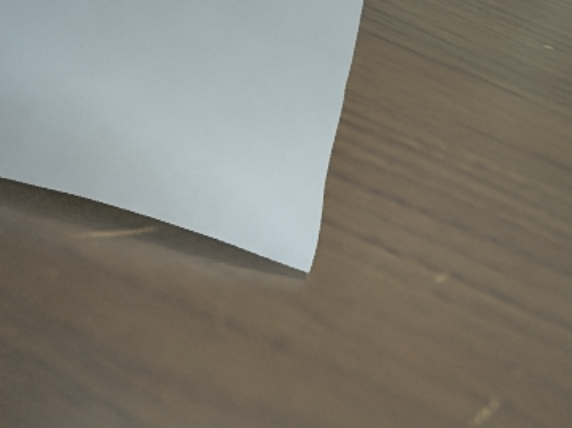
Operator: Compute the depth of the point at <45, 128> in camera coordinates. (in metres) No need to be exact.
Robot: about 0.13 m
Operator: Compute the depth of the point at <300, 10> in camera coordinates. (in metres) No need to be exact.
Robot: about 0.18 m
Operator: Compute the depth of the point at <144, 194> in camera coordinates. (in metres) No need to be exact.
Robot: about 0.12 m
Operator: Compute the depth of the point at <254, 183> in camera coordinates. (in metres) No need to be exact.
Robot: about 0.13 m
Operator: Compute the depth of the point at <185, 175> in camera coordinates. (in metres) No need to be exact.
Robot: about 0.13 m
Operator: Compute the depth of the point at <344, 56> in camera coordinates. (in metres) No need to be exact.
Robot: about 0.17 m
